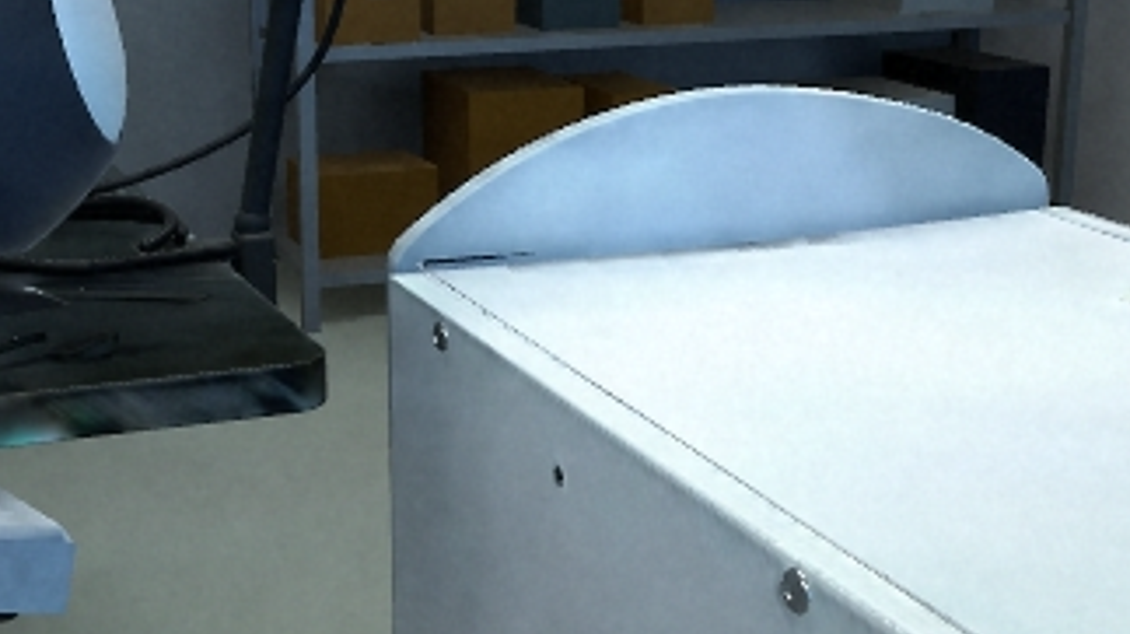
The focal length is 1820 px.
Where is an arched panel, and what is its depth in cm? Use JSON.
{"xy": [820, 183], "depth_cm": 62.2}
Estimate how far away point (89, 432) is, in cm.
70.1
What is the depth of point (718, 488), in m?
0.391
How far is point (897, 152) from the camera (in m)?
0.628
